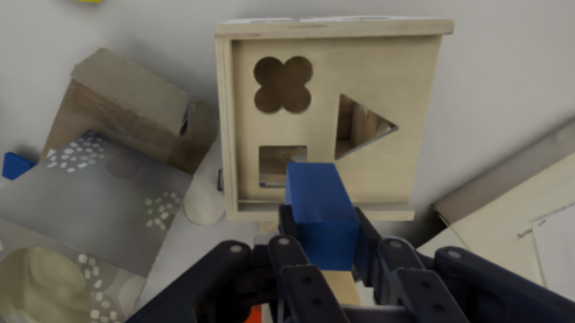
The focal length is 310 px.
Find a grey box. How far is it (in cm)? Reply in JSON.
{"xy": [77, 233], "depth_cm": 19.9}
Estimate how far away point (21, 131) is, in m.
0.361
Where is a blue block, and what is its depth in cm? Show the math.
Position in the image: (314, 185)
Edge pixels: (303, 163), (344, 270)
Size in pixels = √((344 − 303)² + (270 − 163)²) = 115 px
True size ≈ 6.5 cm
Distance from the camera = focal length × true size / size in pixels = 310 × 6.5 / 115 = 17.5 cm
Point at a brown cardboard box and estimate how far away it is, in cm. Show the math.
Position in the image: (122, 89)
Edge pixels: (61, 101), (206, 153)
Size in pixels = √((206 − 61)² + (153 − 101)²) = 154 px
True size ≈ 14.6 cm
Distance from the camera = focal length × true size / size in pixels = 310 × 14.6 / 154 = 29.4 cm
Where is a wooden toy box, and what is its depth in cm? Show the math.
Position in the image: (335, 104)
Edge pixels: (220, 119), (426, 117)
Size in pixels = √((426 − 220)² + (119 − 117)²) = 206 px
True size ≈ 13.9 cm
Distance from the camera = focal length × true size / size in pixels = 310 × 13.9 / 206 = 20.9 cm
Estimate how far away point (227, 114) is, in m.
0.200
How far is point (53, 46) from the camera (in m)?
0.324
